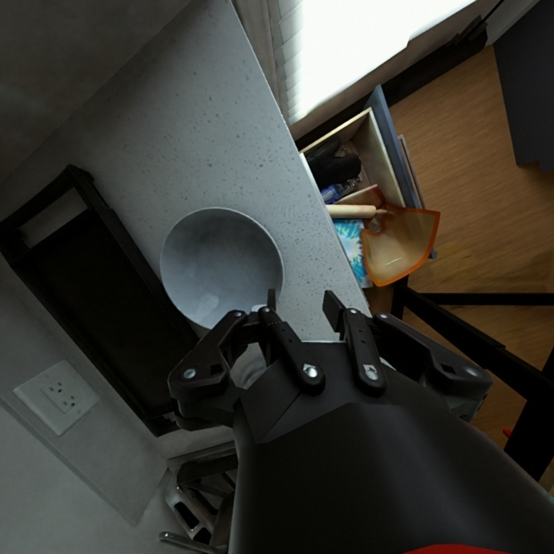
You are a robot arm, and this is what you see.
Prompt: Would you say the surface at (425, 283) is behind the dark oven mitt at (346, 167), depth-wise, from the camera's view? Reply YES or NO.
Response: YES

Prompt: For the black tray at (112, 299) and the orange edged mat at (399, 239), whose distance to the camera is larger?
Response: the orange edged mat

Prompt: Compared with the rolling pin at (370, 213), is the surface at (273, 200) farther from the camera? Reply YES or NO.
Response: NO

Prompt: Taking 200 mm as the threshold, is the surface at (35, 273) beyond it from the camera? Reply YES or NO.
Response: YES

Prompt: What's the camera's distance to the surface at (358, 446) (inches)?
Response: 1.4 in

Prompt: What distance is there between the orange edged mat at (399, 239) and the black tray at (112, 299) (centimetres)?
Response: 108.2 cm

